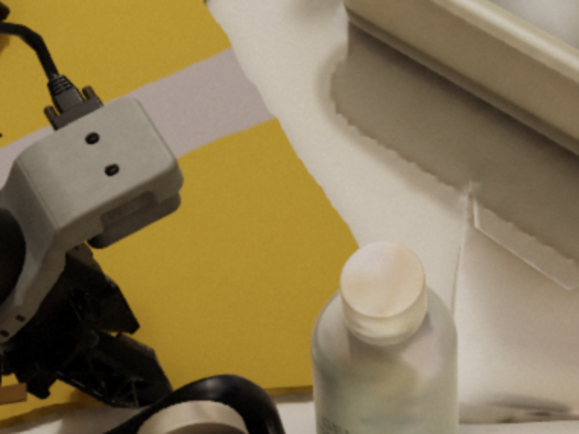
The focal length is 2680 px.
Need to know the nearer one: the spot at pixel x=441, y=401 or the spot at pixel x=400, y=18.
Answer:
The spot at pixel x=441, y=401.
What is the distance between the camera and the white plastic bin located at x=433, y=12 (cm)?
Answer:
Roughly 124.7 centimeters.
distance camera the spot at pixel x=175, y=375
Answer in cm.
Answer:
Roughly 116.8 centimeters.
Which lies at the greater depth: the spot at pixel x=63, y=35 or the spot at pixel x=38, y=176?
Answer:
The spot at pixel x=63, y=35.
